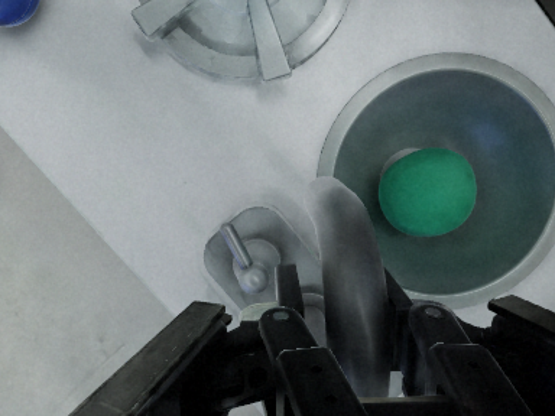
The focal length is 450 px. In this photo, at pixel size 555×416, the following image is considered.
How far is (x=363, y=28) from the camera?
27.8 cm

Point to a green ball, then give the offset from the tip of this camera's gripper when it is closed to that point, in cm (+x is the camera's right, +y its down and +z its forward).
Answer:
[429,202], offset (8.1, -3.3, 12.8)

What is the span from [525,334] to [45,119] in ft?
0.910

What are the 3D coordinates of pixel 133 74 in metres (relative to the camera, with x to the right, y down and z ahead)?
(-0.089, -0.083, 0.275)

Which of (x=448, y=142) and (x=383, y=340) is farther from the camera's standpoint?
(x=448, y=142)

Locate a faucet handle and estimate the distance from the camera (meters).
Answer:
(265, 252), 0.251 meters

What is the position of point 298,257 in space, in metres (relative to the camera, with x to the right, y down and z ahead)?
(0.013, 0.031, 0.278)

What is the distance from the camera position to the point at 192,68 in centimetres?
27.6

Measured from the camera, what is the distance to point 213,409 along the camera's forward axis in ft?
0.377

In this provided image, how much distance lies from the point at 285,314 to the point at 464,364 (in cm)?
4.6

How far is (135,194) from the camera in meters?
0.284

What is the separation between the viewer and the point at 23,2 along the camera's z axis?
246 mm

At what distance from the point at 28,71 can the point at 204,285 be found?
17.3 cm

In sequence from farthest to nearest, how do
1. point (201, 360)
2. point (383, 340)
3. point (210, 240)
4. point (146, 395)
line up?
point (210, 240) > point (383, 340) > point (201, 360) > point (146, 395)

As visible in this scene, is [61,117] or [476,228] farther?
[476,228]

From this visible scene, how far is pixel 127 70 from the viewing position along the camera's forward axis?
275mm

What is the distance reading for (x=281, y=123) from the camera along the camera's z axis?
28.3cm

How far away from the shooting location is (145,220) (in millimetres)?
287

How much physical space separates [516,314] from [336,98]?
19.3cm
